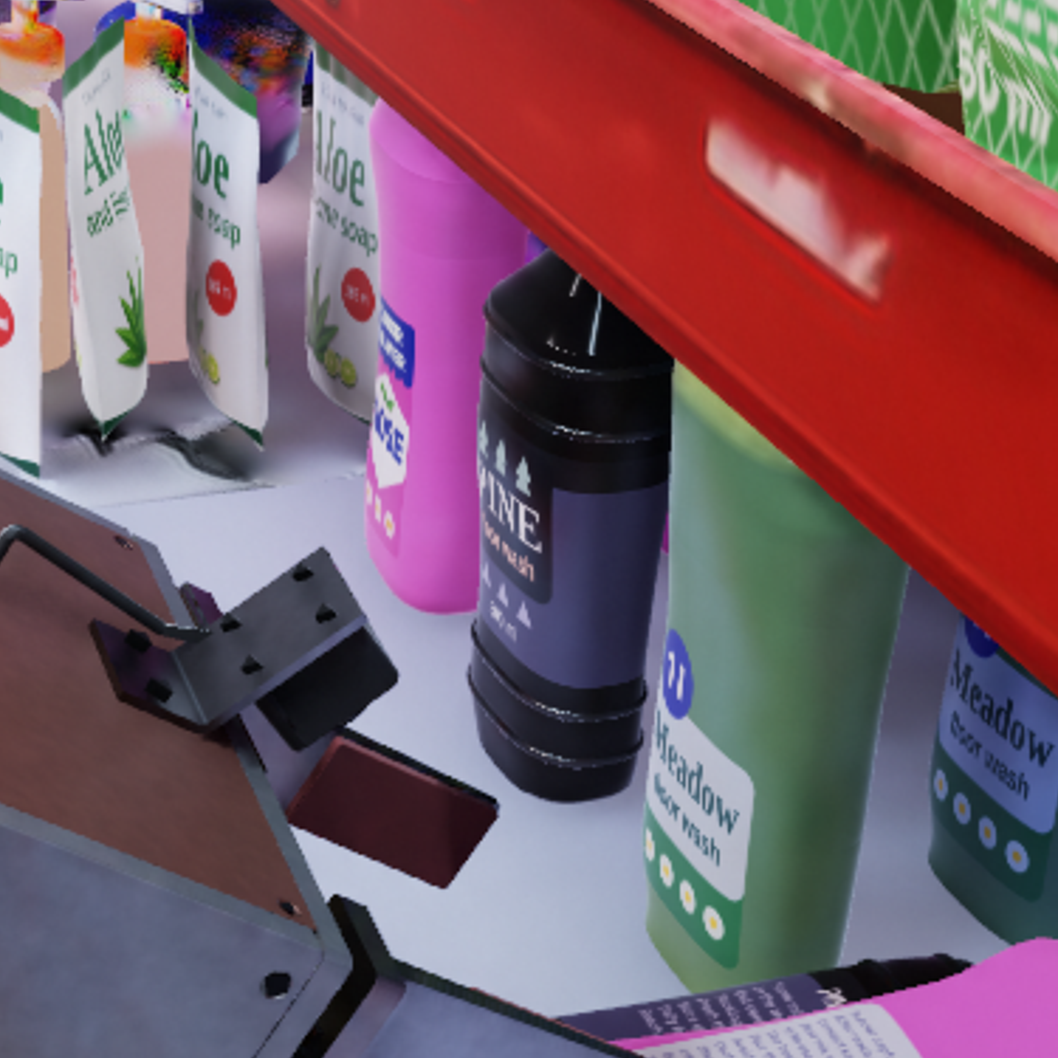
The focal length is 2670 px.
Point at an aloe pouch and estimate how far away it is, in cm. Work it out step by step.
Location: (119, 300)
Endpoints: (96, 37), (113, 425)
Size in pixels = sqrt((113 - 96)^2 + (425 - 37)^2) = 388 px
Actual size: about 14.8 cm
Depth = focal length * actual size / size in pixels = 2670 * 14.8 / 388 = 101.8 cm
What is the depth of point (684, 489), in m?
0.69
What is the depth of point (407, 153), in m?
0.85
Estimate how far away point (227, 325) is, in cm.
102.3
